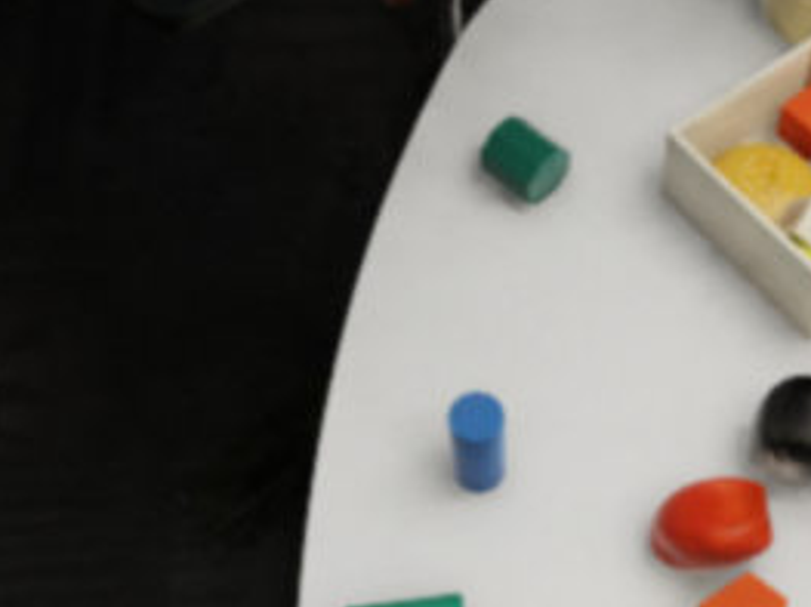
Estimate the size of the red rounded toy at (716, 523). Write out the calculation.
True span ~ 6.5 cm
Opposite edges: (647, 535), (770, 515)
Span in the image = sqrt((770 - 647)**2 + (535 - 515)**2) = 125 px
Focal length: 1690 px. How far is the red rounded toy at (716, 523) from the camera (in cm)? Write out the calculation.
Distance = focal length * true span / span in the image = 1690 * 6.5 / 125 = 87.9 cm
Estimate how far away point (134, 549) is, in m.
1.637
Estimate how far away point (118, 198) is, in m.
1.892
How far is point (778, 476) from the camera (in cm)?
89.1
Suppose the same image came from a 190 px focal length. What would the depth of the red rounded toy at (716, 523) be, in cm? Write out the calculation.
Distance = focal length * true span / span in the image = 190 * 6.5 / 125 = 9.9 cm
